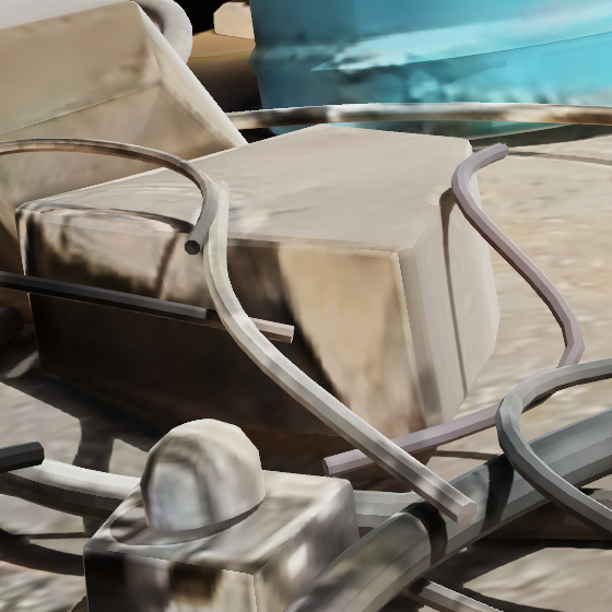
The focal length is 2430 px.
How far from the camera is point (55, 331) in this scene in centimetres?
96.1

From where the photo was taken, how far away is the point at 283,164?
0.968 metres

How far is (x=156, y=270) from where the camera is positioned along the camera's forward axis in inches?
34.59

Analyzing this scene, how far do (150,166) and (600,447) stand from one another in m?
0.375

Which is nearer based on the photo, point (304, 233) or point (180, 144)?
point (304, 233)

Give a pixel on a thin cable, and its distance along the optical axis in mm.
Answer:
[461, 506], 635 mm

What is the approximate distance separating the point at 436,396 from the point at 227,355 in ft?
0.377

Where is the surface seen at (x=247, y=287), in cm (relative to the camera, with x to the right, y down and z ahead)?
(-2.0, -0.6, 82.4)

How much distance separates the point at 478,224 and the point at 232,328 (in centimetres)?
11.7

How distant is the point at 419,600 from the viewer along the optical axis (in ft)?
2.136

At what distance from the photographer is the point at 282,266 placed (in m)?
0.802

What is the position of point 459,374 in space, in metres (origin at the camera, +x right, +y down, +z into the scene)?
(0.050, 0.022, 0.798)

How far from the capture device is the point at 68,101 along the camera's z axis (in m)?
0.982

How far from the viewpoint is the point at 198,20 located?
6.797 feet

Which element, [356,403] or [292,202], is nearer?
[356,403]

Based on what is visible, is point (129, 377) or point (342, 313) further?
point (129, 377)

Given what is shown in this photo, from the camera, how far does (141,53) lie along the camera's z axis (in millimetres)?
1002

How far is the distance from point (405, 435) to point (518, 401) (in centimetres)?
5.1
